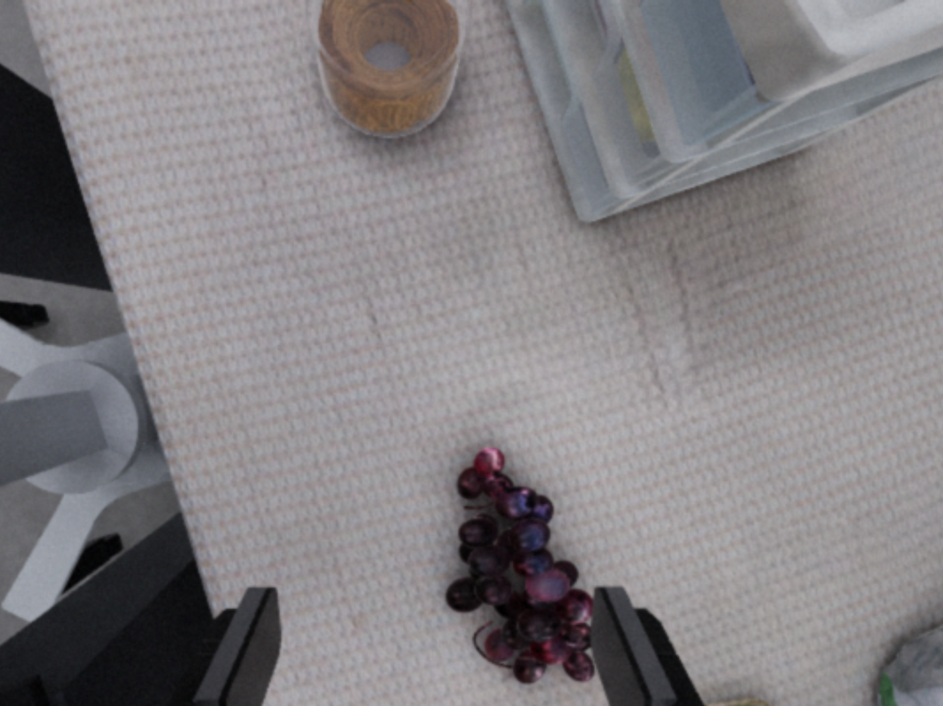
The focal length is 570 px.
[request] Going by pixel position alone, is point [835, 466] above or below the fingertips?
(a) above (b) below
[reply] (a) above
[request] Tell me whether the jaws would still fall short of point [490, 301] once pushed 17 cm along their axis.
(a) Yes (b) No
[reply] (a) Yes
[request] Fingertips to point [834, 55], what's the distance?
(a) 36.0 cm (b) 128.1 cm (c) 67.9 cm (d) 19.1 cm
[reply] (d) 19.1 cm
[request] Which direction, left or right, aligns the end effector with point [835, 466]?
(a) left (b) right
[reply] (b) right
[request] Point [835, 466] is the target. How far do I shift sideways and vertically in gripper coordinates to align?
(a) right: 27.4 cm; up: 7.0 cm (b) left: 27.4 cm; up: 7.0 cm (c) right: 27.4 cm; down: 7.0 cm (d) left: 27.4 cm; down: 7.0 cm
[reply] (c) right: 27.4 cm; down: 7.0 cm
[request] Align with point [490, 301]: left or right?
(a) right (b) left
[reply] (a) right
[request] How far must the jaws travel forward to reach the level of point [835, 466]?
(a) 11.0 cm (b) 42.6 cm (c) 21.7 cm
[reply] (c) 21.7 cm
